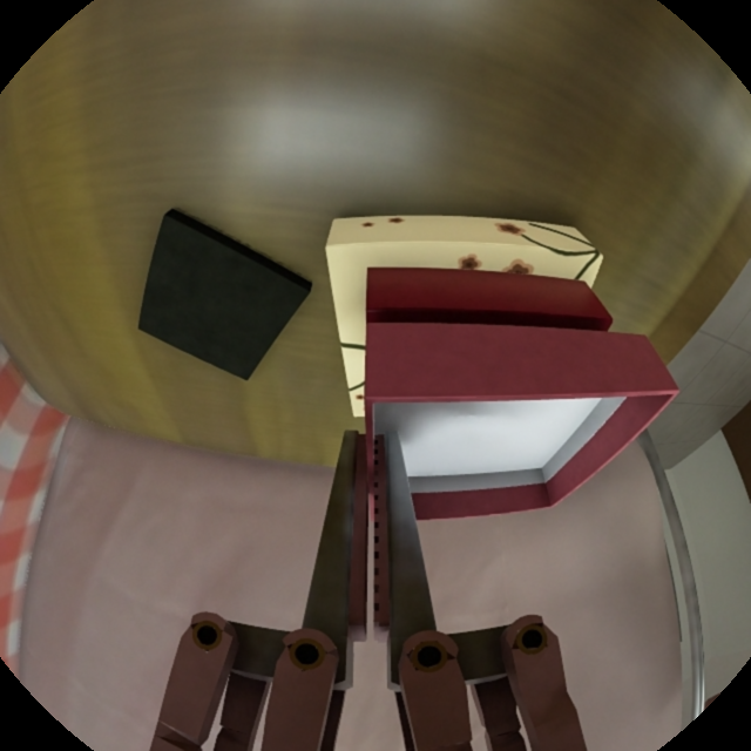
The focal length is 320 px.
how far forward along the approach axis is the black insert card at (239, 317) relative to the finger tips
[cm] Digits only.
7.2
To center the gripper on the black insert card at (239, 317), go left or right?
left
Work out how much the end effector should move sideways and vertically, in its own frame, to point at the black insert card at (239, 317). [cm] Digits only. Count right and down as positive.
-6.7, -2.1
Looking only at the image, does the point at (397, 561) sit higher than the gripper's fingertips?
no
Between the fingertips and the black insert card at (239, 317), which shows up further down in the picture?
the fingertips
